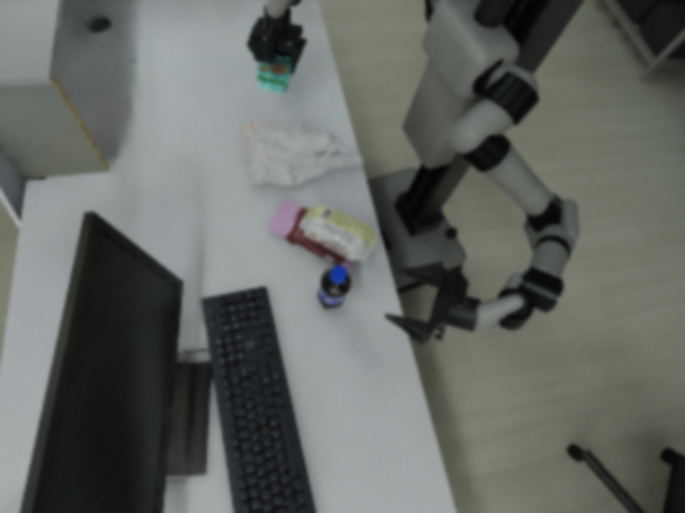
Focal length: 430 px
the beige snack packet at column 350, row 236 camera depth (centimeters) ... 90.3
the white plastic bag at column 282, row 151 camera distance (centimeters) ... 102.7
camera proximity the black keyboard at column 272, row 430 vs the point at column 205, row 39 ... black keyboard at column 272, row 430
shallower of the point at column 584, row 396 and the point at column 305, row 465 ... point at column 305, row 465
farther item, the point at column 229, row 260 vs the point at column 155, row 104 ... point at column 155, row 104
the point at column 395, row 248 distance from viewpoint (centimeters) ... 164.2
